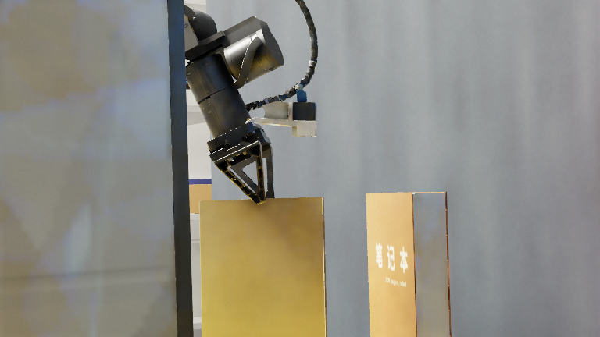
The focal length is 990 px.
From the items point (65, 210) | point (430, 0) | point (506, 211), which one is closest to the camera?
point (65, 210)

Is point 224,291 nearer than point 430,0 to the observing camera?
Yes

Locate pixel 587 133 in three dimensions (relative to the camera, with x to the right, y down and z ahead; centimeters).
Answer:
(51.7, -6.2, 178.2)

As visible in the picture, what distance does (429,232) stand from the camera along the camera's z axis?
3.589 feet

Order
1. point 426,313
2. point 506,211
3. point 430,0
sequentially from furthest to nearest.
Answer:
point 430,0 > point 506,211 > point 426,313

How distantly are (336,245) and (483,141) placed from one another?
60.4 centimetres

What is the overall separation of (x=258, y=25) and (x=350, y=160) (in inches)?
47.35

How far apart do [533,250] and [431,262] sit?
2.888 feet

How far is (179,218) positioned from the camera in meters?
0.872

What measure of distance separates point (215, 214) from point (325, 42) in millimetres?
1313

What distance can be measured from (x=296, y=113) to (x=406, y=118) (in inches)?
39.72

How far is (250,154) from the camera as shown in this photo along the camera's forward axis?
1244 mm

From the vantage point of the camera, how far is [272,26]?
2755 millimetres

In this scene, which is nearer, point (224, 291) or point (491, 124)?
point (224, 291)

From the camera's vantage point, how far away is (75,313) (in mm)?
820

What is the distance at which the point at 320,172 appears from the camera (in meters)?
2.564

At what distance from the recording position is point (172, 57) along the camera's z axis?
0.874 meters

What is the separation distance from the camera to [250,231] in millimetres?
1290

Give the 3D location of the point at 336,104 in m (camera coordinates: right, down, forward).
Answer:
(0.092, -0.163, 2.502)

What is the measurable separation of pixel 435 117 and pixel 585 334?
597 millimetres

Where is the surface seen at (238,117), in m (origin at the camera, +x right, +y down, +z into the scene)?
(-0.080, -0.066, 1.289)

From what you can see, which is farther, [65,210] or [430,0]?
[430,0]
